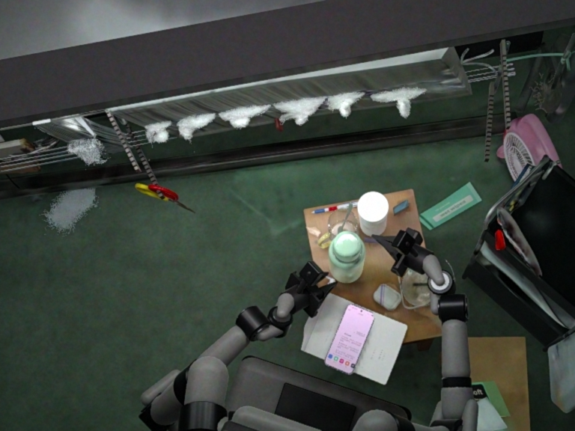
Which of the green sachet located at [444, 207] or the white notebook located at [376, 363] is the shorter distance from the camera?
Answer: white notebook
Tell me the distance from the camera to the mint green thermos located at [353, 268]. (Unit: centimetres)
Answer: 228
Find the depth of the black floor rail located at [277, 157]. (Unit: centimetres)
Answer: 298
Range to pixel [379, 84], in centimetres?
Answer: 223
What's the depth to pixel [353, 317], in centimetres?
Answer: 242
